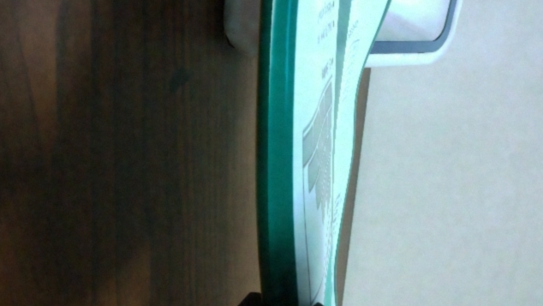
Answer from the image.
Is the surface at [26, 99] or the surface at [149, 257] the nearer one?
The surface at [26, 99].
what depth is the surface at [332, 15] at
About 0.148 m.
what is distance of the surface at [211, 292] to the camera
About 0.376 m.
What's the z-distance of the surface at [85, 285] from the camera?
About 0.263 m.
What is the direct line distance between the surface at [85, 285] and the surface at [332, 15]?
About 0.176 m.
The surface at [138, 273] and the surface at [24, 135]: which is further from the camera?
The surface at [138, 273].
